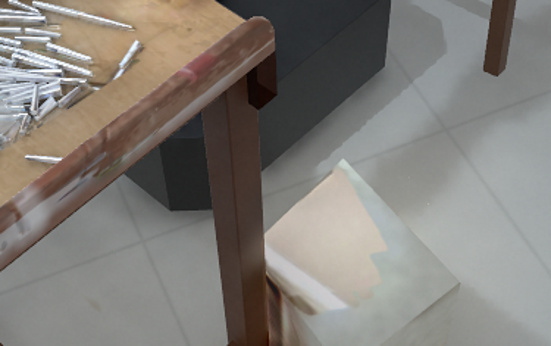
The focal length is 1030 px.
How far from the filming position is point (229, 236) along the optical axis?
1320 mm

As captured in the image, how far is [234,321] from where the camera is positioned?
1.507 meters

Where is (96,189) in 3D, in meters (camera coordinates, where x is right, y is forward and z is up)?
(-0.170, 0.964, -0.015)

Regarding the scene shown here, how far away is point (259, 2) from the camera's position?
192.1 centimetres

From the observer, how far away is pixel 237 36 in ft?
3.319

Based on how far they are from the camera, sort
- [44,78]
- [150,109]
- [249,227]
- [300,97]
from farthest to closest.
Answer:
1. [300,97]
2. [249,227]
3. [44,78]
4. [150,109]

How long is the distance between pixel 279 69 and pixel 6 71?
2.744 feet

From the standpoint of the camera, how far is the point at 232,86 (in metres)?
1.092

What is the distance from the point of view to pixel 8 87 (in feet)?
3.345

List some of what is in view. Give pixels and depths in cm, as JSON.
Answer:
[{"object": "long silver brush handle", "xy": [46, 6], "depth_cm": 109.1}]

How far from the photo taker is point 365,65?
202.8 cm

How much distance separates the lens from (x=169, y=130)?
1.006 m

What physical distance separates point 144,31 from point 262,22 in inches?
5.16

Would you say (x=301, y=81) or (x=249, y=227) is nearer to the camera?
(x=249, y=227)

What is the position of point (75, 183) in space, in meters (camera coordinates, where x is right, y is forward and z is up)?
(-0.183, 0.933, -0.009)

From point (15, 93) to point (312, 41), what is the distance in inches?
35.96

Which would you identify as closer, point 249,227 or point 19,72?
point 19,72

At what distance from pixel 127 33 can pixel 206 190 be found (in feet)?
2.591
